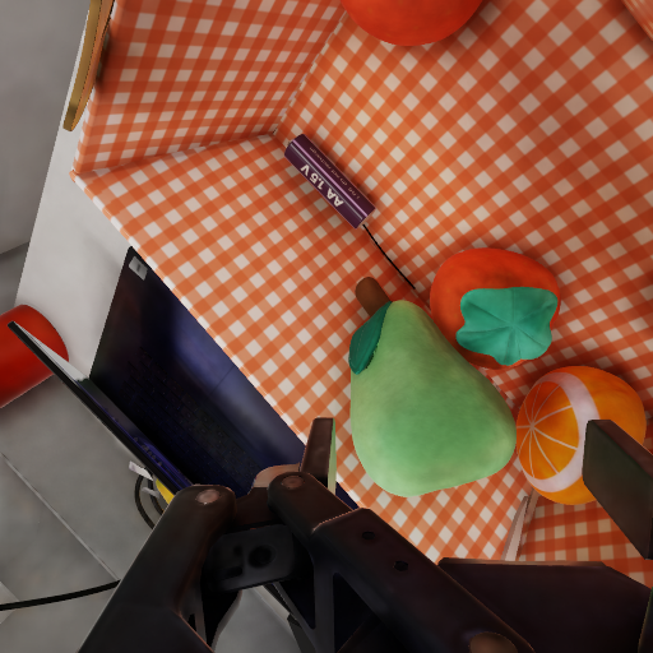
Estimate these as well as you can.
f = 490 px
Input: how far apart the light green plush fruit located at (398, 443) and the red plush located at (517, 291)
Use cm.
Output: 7.3 cm
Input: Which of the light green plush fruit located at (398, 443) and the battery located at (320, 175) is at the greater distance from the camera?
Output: The battery
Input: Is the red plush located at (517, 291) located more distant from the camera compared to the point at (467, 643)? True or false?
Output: True
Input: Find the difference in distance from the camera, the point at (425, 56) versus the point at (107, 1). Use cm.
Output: 7.6 cm
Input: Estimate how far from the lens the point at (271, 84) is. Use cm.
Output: 21.1 cm
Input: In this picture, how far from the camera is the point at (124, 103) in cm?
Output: 17.5 cm
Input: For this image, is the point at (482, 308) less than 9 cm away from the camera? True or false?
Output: False
